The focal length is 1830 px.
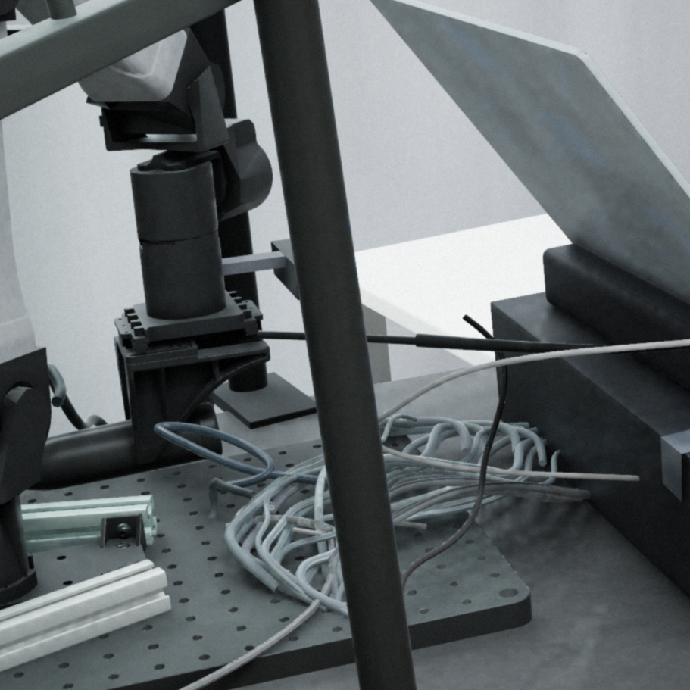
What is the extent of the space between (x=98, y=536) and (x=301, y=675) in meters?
0.210

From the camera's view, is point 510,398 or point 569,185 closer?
point 569,185

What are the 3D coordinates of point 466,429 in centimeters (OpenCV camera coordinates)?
(8.4, 5.8, 125.2)

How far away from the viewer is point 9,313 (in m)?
1.072

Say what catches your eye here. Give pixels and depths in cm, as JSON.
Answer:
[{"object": "laptop", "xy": [525, 102], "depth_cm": 105.8}]

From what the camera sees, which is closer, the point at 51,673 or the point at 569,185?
the point at 51,673

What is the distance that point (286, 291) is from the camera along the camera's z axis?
305.0 cm

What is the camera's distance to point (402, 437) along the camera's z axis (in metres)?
1.293

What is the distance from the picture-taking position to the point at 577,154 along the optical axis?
1.052 metres

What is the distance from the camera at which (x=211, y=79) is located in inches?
49.18

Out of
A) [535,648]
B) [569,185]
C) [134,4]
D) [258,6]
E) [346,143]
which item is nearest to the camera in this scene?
[134,4]

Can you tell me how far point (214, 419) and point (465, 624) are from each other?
1.104ft

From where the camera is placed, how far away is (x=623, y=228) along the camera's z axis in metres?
1.108

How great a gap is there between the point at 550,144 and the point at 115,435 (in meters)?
0.398

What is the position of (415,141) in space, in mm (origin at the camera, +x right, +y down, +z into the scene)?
(118, -341, 3067)

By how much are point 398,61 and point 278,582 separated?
2047 millimetres

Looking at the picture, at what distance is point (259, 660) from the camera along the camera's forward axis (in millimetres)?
1005

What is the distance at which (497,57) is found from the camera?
3.369 ft
